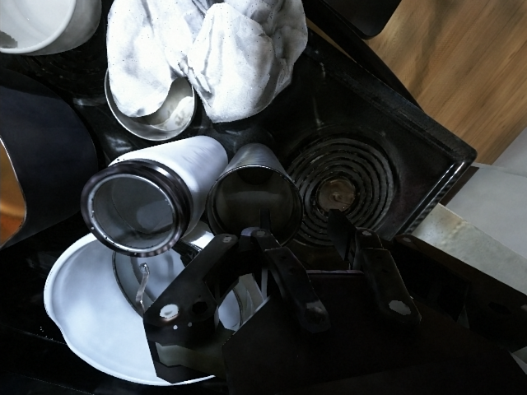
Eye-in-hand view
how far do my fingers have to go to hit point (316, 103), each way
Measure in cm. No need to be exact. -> Right 6 centimeters; up 10 centimeters; forward 20 centimeters
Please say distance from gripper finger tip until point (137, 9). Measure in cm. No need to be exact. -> 28 centimeters
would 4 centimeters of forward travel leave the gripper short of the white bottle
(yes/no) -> Yes
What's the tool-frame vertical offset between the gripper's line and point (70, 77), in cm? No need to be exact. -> Up 13 centimeters
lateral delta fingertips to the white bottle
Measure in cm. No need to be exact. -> Left 14 centimeters
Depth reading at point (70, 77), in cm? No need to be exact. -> 29 centimeters
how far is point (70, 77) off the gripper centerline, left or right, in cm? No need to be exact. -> Left 28 centimeters
